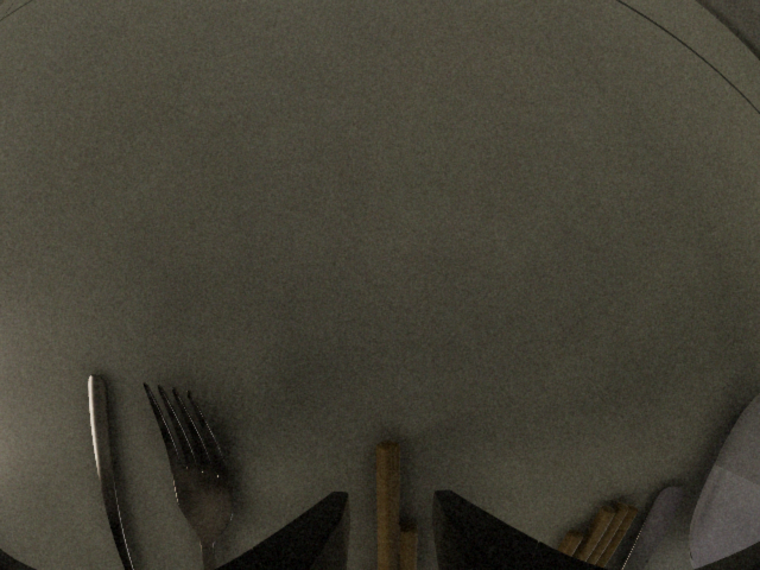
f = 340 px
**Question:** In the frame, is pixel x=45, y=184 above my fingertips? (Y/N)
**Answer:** Y.

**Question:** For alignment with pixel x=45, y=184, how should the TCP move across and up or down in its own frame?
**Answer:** Go 15.9cm left and 10.5cm up.

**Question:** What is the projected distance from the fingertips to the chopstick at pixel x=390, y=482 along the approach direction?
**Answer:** 1.3cm in the pointing direction.

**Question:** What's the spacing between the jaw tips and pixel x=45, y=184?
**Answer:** Looks like 19.2cm.

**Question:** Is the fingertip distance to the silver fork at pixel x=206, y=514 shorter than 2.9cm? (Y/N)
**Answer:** N

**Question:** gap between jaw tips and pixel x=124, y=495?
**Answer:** 11.4cm.

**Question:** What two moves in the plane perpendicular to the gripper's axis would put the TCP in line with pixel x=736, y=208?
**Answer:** The gripper should go 17.2cm right and 9.5cm up.

